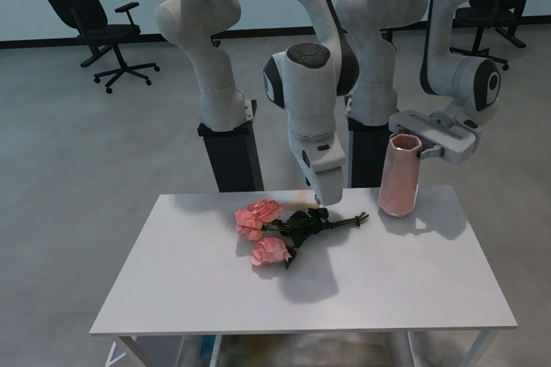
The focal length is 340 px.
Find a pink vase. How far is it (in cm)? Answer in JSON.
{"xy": [404, 176], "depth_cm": 73.5}
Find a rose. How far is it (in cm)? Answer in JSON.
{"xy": [262, 216], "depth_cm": 72.1}
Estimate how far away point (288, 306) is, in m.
0.659
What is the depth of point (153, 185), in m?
2.161
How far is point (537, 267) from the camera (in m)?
1.571
